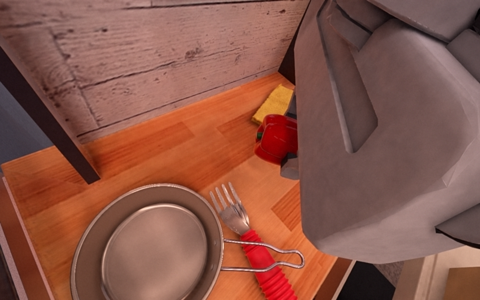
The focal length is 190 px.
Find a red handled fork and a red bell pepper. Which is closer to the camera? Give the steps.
Red handled fork: pixel (230, 215), depth ≈ 19.7 cm
Red bell pepper: pixel (272, 138), depth ≈ 15.7 cm
Comparison: 15.7 < 19.7
Closer: red bell pepper
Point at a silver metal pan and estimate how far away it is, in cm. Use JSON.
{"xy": [181, 234], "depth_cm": 17.7}
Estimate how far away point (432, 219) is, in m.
0.051
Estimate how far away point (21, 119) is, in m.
0.448
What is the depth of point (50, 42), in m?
0.129
